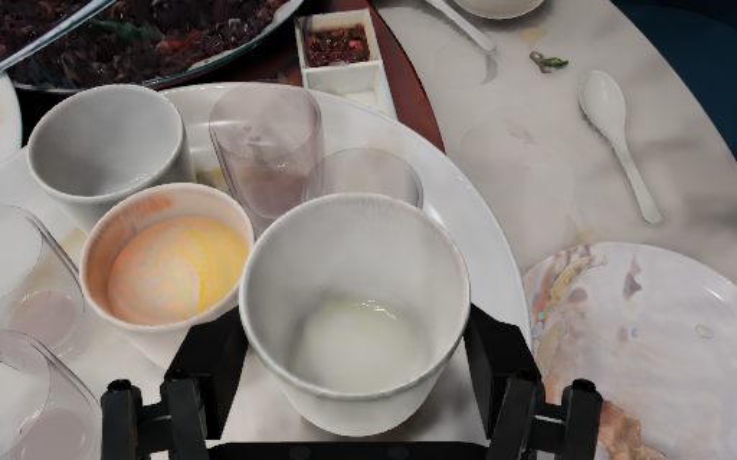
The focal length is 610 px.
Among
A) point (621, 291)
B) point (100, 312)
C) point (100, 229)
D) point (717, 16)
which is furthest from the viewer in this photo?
point (717, 16)

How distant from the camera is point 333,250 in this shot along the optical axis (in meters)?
0.232

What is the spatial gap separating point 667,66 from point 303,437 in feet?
1.736

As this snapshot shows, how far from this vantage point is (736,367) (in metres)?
0.424

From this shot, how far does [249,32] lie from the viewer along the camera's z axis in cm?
50.3

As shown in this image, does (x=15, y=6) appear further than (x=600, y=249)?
Yes

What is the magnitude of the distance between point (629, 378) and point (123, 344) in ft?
1.072

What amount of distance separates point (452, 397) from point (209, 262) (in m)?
0.127

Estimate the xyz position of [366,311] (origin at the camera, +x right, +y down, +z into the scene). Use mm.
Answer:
(-1, 34, 254)

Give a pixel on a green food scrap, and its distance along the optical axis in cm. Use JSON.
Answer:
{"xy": [549, 63], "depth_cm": 60.5}

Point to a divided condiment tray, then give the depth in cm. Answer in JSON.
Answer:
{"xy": [367, 85], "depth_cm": 50.9}

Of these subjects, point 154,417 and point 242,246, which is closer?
point 154,417

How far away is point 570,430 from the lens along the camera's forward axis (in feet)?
0.399

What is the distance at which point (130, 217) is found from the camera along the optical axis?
27.5 cm

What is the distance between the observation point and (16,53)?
0.417m

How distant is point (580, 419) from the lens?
0.125 meters

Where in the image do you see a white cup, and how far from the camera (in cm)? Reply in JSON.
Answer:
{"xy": [377, 315], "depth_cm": 25.3}

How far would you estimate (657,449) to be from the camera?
394mm

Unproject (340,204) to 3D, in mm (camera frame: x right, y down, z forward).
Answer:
(-10, -9, 212)

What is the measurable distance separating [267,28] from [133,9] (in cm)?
11.9
